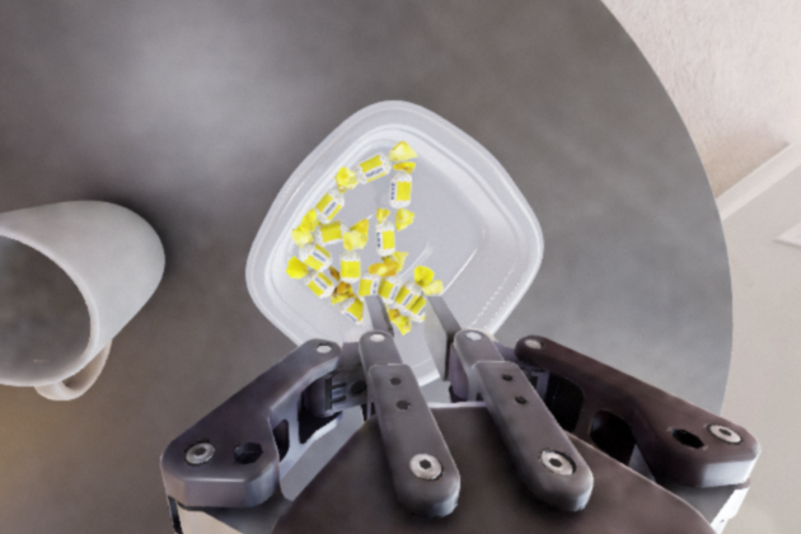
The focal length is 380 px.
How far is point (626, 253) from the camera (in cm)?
31.2
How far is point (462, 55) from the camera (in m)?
0.252
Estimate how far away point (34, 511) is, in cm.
37.1
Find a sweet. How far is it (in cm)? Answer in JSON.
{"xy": [396, 200], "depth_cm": 27.0}
